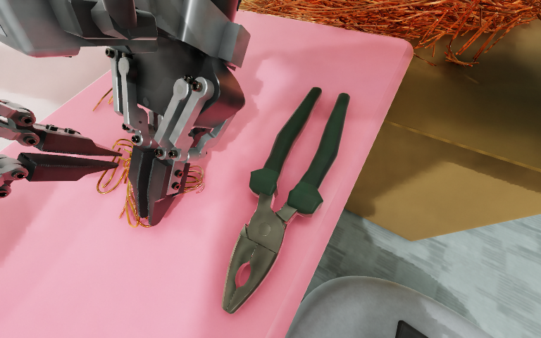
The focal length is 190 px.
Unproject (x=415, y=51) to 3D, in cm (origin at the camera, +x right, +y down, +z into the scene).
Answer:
(20.2, -16.4, 26.2)

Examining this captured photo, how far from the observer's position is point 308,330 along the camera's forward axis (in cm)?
41.3

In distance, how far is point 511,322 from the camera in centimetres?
56.1

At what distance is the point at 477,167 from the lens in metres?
0.316

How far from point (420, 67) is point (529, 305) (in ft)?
2.876

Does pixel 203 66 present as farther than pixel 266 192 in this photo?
No

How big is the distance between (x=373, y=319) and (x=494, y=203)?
1.095 feet

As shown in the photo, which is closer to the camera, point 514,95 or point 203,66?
point 203,66

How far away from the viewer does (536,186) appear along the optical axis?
0.289m

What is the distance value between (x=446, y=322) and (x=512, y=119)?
1.459 feet

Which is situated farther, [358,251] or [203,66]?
[358,251]

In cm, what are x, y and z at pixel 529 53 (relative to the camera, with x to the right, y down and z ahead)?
(32.4, -14.4, 23.4)

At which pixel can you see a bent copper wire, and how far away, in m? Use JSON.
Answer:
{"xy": [196, 186], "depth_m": 0.174}

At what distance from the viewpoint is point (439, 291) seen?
0.613 metres

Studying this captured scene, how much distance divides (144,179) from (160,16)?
10.6 centimetres

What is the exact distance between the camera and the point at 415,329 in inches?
15.28

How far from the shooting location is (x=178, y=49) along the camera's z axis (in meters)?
0.103

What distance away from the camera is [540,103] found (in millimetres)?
202
